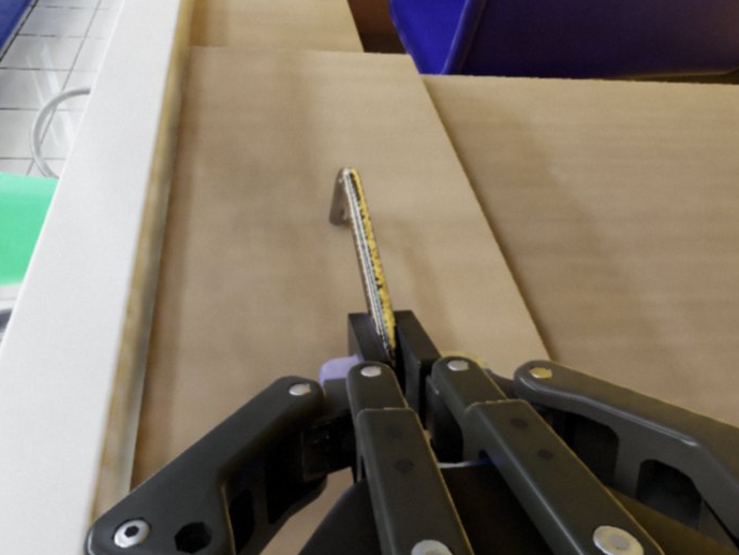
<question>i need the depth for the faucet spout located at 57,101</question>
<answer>Estimated at 903 mm.</answer>
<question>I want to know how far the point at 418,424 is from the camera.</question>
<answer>It's roughly 99 mm from the lens.</answer>
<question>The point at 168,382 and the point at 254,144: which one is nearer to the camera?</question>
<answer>Looks like the point at 168,382.</answer>
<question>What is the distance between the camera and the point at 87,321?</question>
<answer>Its depth is about 158 mm.</answer>
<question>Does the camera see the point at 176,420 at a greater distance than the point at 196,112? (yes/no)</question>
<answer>no</answer>
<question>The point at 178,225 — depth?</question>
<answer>Looks like 215 mm.</answer>
